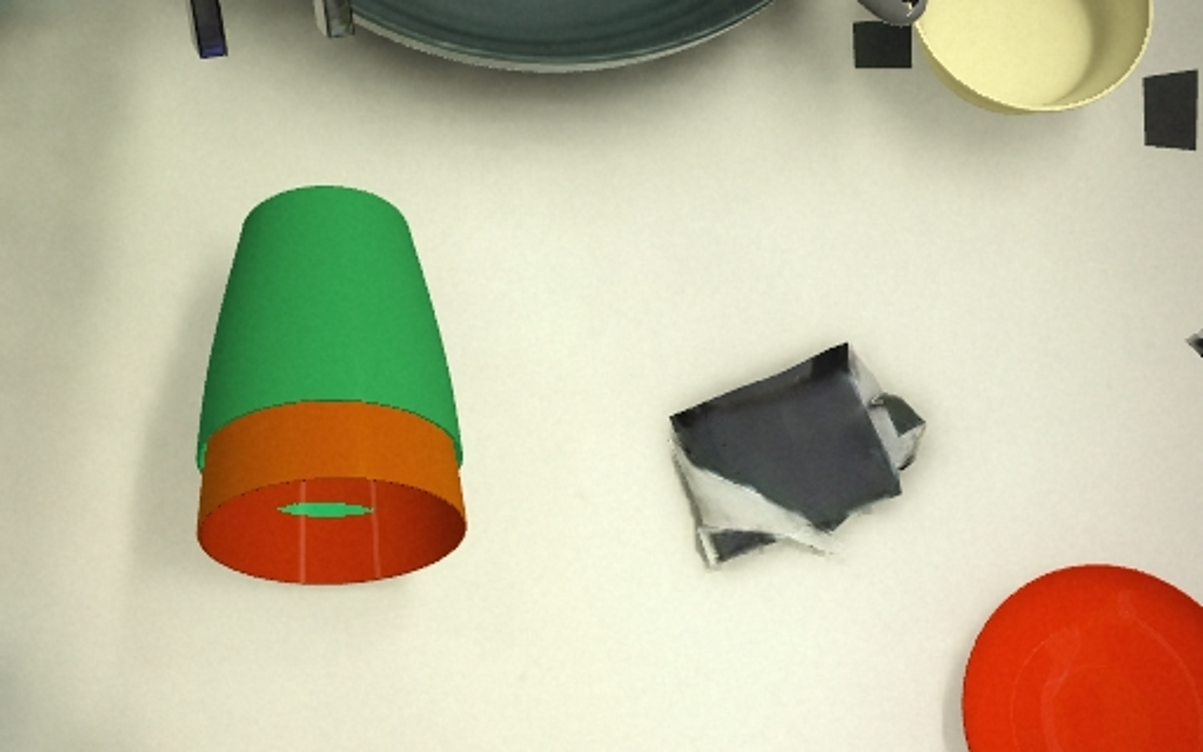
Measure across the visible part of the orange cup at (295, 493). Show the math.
Real span: about 7.4 cm
Opposite edges: (200, 493), (462, 493)
Span in the image = 462 - 200 = 262 px
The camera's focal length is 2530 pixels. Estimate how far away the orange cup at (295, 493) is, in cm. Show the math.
Distance = focal length * real span / span in the image = 2530 * 7.4 / 262 = 71.5 cm
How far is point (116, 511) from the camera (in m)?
0.765
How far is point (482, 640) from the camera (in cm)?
76.9
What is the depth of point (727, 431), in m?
0.794
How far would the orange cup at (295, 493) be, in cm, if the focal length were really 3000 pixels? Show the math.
Distance = focal length * real span / span in the image = 3000 * 7.4 / 262 = 84.7 cm
